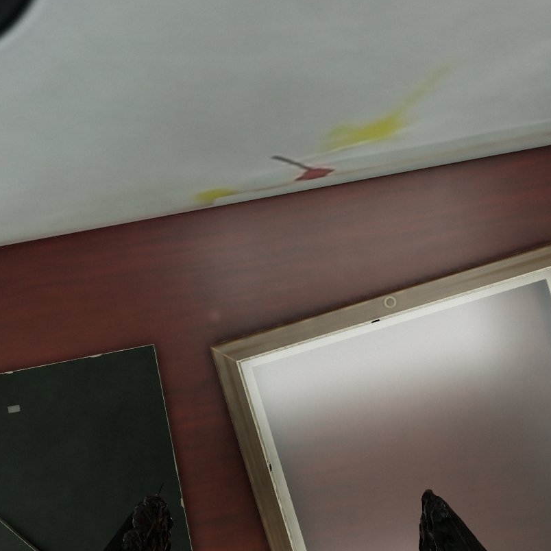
Query: how much farther is the spot at (360, 266) compared to the spot at (297, 129)
(in centimeters) Digits only.
Result: 10.1
Query: Estimate the distance that separates the spot at (360, 266) and the spot at (22, 526). (in centimeters) Digits only.
Result: 28.1
Query: The spot at (517, 146) to the spot at (138, 60), how far in centimeters? Digits only.
Result: 25.6
Query: How far does the spot at (357, 151) lie from the point of view of this shot in centimeters? Digits only.
Result: 26.2
Query: How much farther off is the spot at (517, 146) than the spot at (138, 60) in centimeters? Digits only.
Result: 16.4
Query: Estimate how far the spot at (224, 90) lies from the spot at (297, 129) in the physical scene. (in centimeters) Digits only.
Result: 5.4
